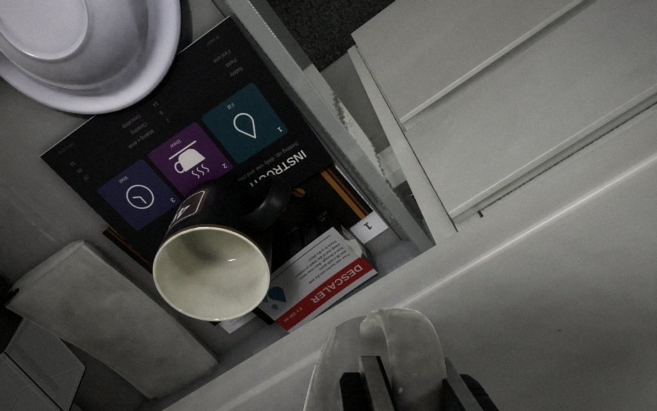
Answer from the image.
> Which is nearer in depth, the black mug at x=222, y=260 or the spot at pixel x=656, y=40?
spot at pixel x=656, y=40
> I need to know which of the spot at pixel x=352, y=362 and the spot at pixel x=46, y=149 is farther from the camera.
spot at pixel x=46, y=149
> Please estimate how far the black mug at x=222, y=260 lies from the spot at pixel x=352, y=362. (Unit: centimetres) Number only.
30.2
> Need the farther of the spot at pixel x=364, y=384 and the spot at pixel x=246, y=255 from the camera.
spot at pixel x=246, y=255
